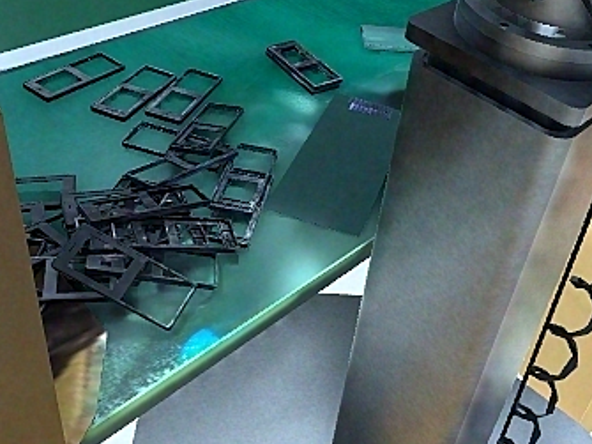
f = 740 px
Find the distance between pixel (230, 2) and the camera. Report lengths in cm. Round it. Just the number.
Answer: 123
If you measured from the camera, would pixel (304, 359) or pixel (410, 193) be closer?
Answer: pixel (410, 193)
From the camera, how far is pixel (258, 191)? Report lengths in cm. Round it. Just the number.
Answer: 87
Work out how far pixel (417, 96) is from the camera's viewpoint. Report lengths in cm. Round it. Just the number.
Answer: 56
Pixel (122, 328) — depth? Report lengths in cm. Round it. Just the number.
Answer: 72
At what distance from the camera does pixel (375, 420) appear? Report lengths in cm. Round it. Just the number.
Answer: 80
